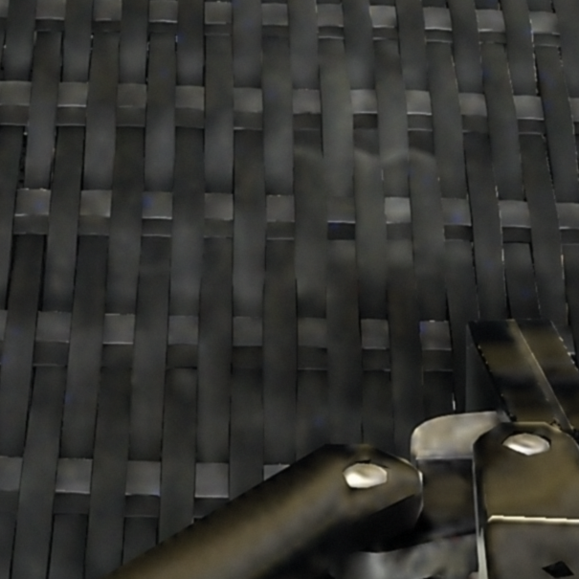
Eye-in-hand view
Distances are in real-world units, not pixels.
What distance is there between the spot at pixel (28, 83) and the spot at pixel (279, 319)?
6.2 cm.
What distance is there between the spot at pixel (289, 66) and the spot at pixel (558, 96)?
5.0 cm.
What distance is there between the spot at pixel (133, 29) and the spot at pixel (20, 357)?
6.5 cm.
